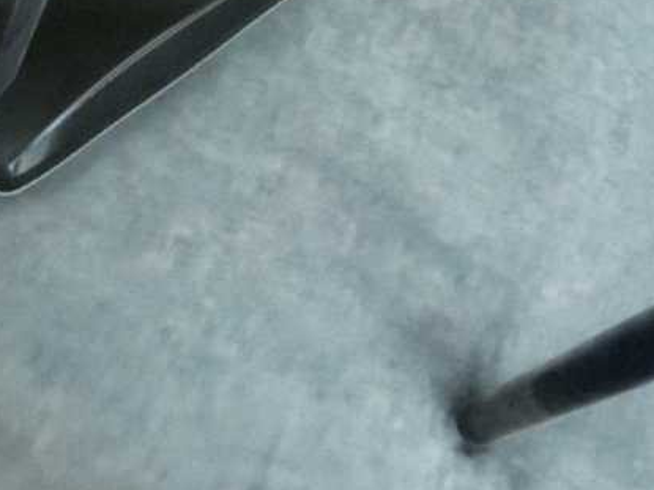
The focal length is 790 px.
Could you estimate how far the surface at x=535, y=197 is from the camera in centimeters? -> 31.6
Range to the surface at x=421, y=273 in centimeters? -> 30.9
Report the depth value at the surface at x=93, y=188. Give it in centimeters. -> 26.3
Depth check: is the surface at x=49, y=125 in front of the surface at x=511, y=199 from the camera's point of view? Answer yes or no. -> yes
